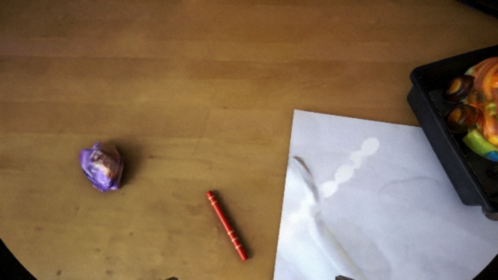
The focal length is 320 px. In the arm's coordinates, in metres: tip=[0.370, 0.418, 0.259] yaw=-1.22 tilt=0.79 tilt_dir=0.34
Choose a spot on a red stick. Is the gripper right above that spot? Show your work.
Red stick: at (229, 226)
Going straight down, the gripper lands at: (253, 267)
Gap right in the picture ~ -0.026 m
Gap up in the picture ~ 0.042 m
Picture right, in the arm's axes = (cos(yaw), sin(yaw)) = (cos(-1.22), sin(-1.22)) = (0.344, -0.939)
Picture up, in the arm's axes = (-sin(yaw), cos(yaw)) = (0.939, 0.344)
Move = gap right * picture right + gap up * picture up = -0.026 * (0.344, -0.939) + 0.042 * (0.939, 0.344) = (0.030, 0.039) m
Target = tip + move = (0.370, 0.418) + (0.030, 0.039) = (0.400, 0.457) m
Distance to move = sqrt(0.030**2 + 0.039**2) = 0.049 m
Lined up (within 0.02 m)? 0.049 >= 0.02, so no
